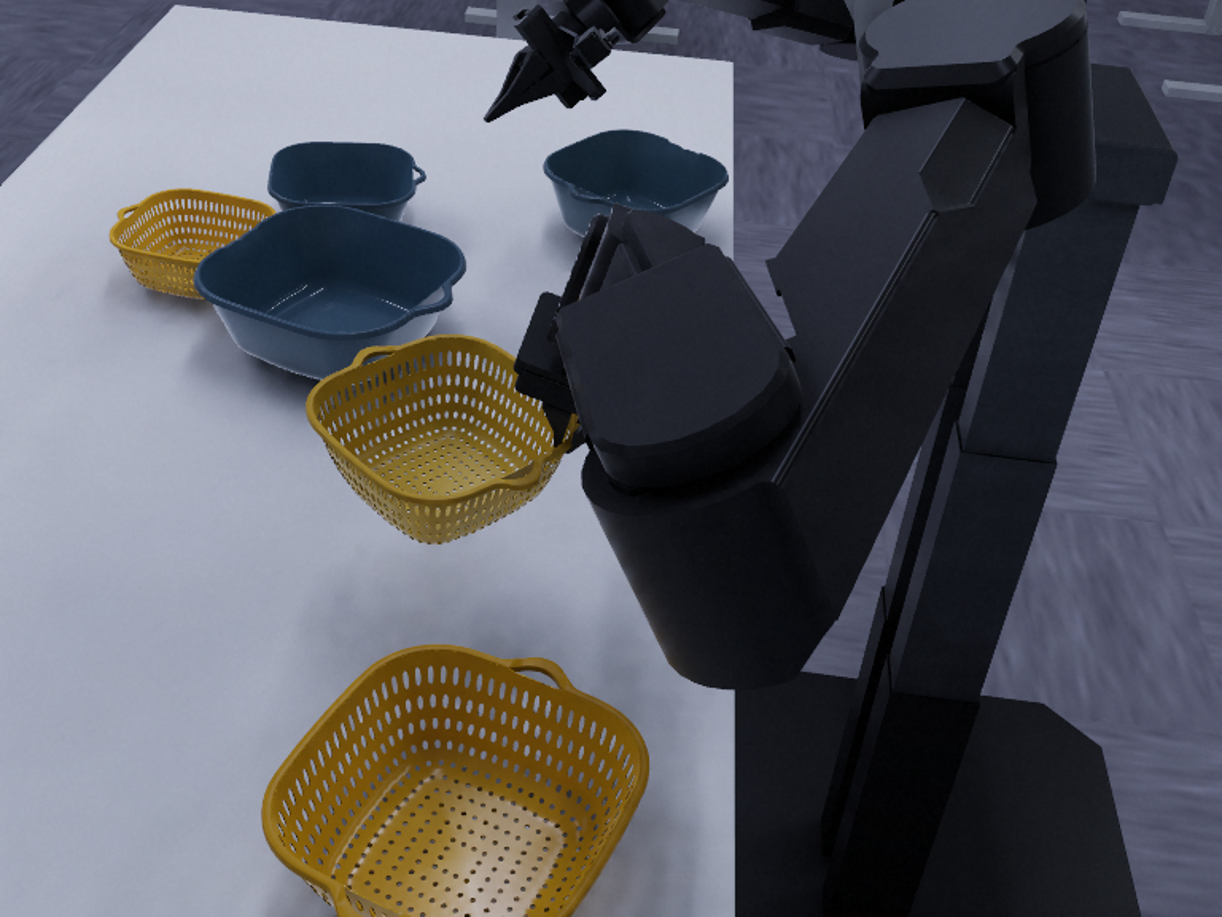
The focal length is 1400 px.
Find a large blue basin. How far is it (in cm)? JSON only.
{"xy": [311, 301], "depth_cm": 136.8}
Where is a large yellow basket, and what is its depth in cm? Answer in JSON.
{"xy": [465, 863], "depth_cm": 85.5}
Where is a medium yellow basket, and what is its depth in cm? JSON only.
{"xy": [420, 515], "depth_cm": 90.0}
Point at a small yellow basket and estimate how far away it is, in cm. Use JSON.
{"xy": [182, 279], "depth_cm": 132.4}
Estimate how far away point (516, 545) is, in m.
1.10
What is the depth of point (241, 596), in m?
1.03
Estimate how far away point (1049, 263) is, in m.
0.98
